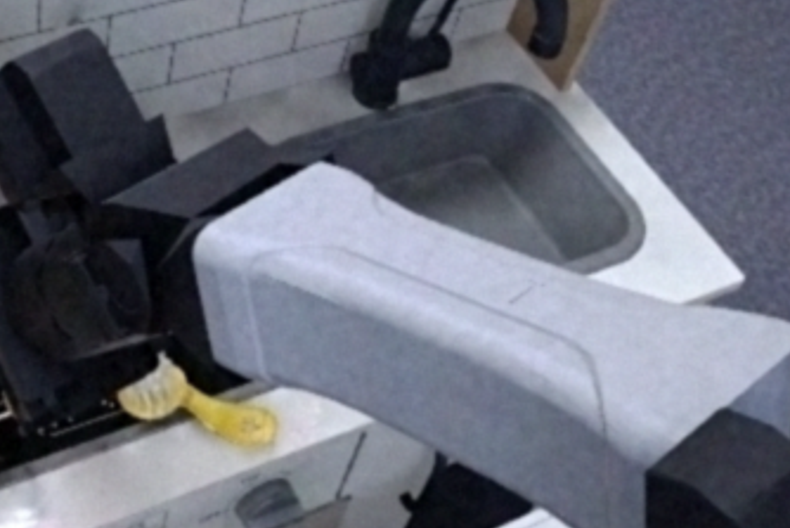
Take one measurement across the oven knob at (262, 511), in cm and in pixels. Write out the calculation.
Physical span: about 3.8 cm
Endpoints: (241, 522), (296, 495)
Apparent span = sqrt((296 - 241)^2 + (522 - 495)^2) = 61 px
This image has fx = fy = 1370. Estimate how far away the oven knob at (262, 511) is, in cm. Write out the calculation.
Distance from the camera = focal length * physical span / apparent span = 1370 * 3.8 / 61 = 85.3 cm
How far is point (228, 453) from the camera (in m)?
0.799
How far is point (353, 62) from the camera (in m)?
0.971
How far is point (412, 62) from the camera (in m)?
0.970
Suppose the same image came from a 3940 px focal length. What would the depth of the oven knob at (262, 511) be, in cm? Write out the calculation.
Distance from the camera = focal length * physical span / apparent span = 3940 * 3.8 / 61 = 245.4 cm
